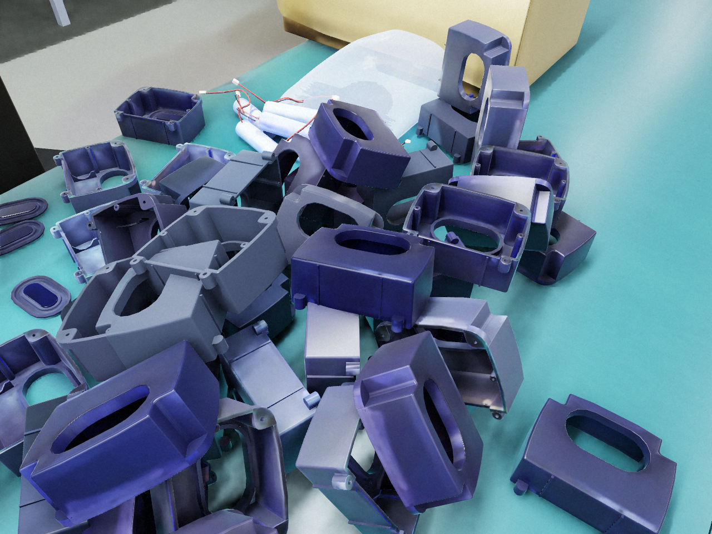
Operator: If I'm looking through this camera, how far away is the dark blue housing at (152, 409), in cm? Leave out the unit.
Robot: 22.1
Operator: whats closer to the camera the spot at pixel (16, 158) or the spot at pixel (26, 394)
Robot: spot at pixel (26, 394)
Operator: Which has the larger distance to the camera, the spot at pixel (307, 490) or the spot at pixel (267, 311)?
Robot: spot at pixel (267, 311)
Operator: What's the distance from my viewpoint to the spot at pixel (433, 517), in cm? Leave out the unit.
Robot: 30.8
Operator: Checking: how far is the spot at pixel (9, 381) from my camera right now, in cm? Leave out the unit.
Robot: 35.4
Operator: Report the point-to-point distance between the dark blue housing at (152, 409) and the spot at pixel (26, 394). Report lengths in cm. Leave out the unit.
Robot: 19.4
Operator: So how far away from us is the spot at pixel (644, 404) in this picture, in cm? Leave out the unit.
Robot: 36.3
